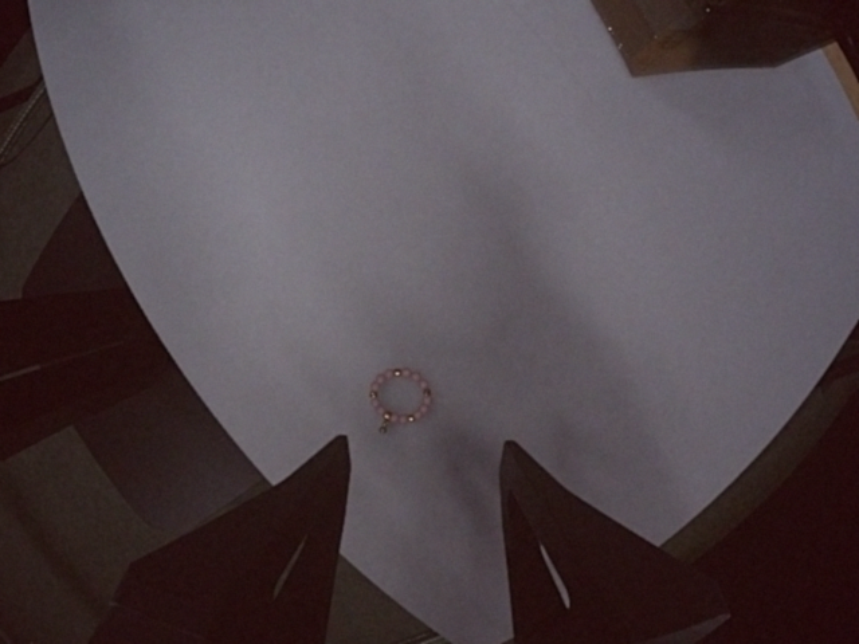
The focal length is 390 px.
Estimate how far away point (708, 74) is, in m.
0.151
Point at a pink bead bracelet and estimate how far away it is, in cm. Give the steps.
Pixel: (384, 412)
Edge pixels: (371, 405), (429, 388)
Size in the image = √((429 - 371)² + (405 - 388)²) = 60 px
Real size ≈ 2.6 cm
Depth = focal length · real size / size in the image = 390 · 2.6 / 60 = 16.9 cm
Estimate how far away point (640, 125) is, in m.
0.155
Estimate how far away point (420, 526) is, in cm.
17.8
